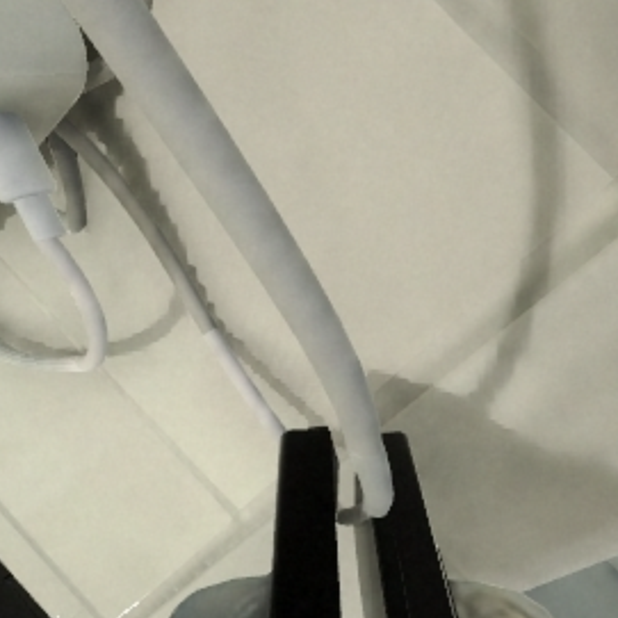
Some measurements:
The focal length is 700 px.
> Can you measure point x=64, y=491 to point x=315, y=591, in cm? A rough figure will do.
15 cm
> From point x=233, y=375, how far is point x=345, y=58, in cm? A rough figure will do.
6 cm
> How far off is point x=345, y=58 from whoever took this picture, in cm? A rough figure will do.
10 cm
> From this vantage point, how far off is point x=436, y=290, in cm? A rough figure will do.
10 cm
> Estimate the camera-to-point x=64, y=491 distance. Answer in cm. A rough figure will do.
20 cm
